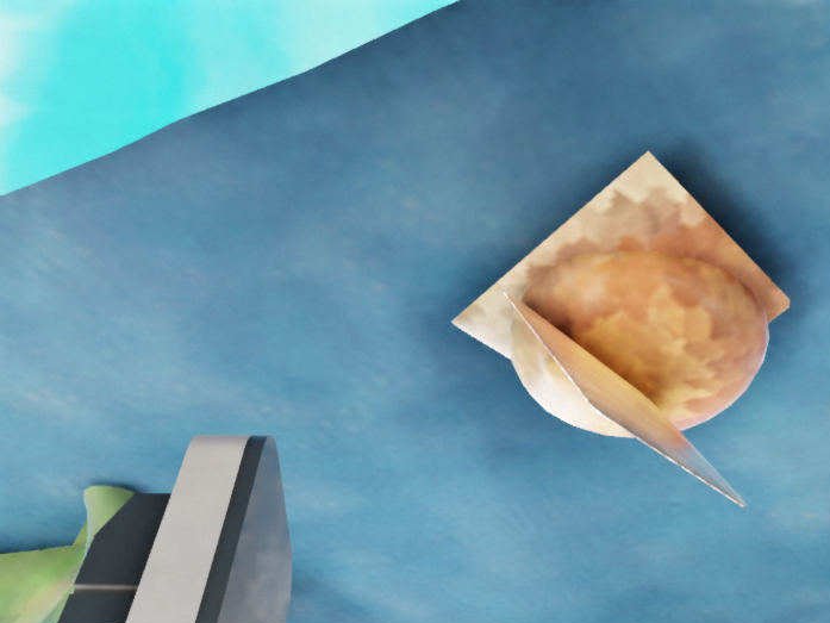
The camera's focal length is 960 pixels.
Input: distance left right from fingers to point (713, 461) (cm)?
Output: Right by 2.6 cm.
Input: Is point (722, 437) further left than the gripper is? Return a boolean.
Output: False
Input: If we only count the gripper's forward direction, how far is point (601, 305) from the fingertips (cm)?
Output: 1.8 cm.
Input: Tell me if the tool tip is pointed at point (601, 305) with no more than 2.8 cm of miss. Return a boolean.
Output: True
Input: How far ahead along the tool axis is point (713, 461) from the TCP (cm)?
Output: 4.2 cm.
Input: How far should I advance the hand so its fingertips are level with point (722, 437) (cm)?
Output: 4.1 cm.
